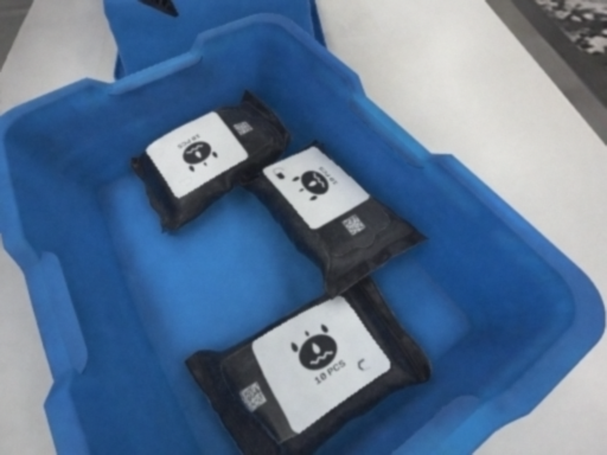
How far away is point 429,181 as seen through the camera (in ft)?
0.662

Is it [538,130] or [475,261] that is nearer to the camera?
[475,261]

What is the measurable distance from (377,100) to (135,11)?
0.802 feet

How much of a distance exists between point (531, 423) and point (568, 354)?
0.285 ft

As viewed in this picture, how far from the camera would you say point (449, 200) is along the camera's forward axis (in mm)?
195

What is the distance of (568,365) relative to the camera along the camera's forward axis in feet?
0.447

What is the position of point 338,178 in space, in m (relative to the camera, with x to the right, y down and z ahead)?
(0.026, -0.037, 0.238)

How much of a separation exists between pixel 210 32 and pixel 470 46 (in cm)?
29.8

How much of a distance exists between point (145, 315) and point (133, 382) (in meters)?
0.060

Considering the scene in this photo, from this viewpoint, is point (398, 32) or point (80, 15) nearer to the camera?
point (398, 32)

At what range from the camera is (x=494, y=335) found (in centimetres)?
18.5

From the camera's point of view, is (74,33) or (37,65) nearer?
(37,65)

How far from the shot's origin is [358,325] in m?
0.191

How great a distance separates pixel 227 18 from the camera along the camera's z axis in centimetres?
30.7

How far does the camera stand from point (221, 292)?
0.767ft

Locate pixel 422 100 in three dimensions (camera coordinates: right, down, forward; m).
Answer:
(0.124, -0.132, 0.330)

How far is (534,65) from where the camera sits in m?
0.352
